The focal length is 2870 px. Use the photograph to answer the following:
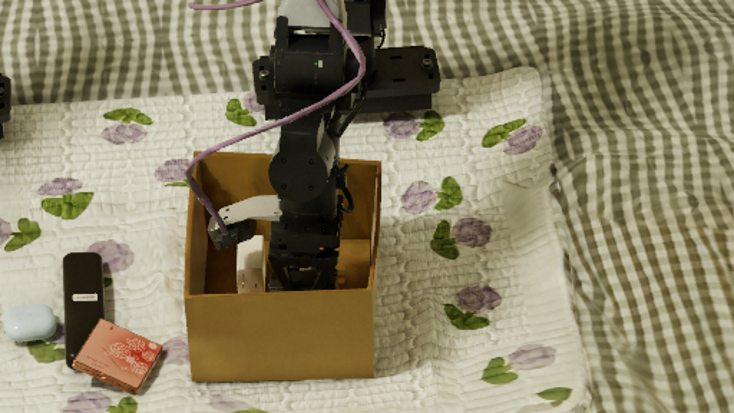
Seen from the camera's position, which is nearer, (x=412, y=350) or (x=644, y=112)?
(x=412, y=350)

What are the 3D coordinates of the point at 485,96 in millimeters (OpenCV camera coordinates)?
(129, -120, 3140)

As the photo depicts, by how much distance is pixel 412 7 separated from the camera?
3.27 metres

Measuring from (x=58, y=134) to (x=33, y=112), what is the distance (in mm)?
49

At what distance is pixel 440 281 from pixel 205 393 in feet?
0.92

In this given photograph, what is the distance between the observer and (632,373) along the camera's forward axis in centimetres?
277.5

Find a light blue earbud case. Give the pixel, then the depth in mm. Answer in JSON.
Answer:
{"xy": [29, 316], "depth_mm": 2883}

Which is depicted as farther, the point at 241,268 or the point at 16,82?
the point at 16,82

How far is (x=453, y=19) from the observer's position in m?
3.25

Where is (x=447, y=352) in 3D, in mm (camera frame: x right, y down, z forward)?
(80, 144, 2849)

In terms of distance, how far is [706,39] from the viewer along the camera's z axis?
315.1 cm

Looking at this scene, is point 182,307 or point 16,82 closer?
point 182,307

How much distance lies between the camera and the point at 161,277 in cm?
292.9

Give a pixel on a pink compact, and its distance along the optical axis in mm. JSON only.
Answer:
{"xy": [116, 362], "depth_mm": 2826}

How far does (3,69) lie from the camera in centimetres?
319.2

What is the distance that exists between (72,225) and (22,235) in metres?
0.05

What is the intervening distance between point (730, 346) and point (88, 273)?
65.6 centimetres

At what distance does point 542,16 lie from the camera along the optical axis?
127.64 inches

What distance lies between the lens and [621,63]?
313.8 cm
